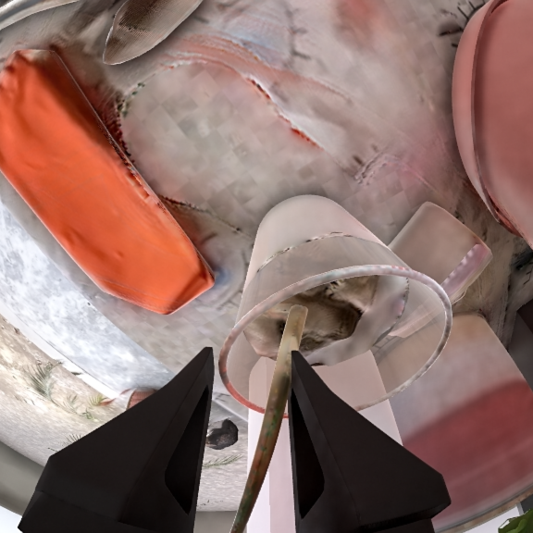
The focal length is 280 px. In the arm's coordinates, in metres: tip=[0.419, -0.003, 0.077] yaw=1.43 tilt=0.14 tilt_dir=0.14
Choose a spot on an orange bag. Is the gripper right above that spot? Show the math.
Orange bag: pixel (38, 105)
Going straight down, the gripper lands at: (251, 320)
Gap right in the image ≈ -0.127 m
Gap up in the image ≈ 0.103 m
Image right, in the arm's axes = (cos(yaw), sin(yaw)) = (cos(1.43), sin(1.43)) = (0.140, 0.990)
Image up, in the arm's axes = (-sin(yaw), cos(yaw)) = (-0.990, 0.140)
Move = gap right × image right + gap up × image up = -0.127 × (0.140, 0.990) + 0.103 × (-0.990, 0.140) = (-0.120, -0.111) m
Goal = tip + move = (0.419, -0.003) + (-0.120, -0.111) = (0.299, -0.114) m
Distance to move = √((-0.120)² + (-0.111)²) = 0.163 m
Lined up (within 0.02 m)? 0.163 ≥ 0.02, so no
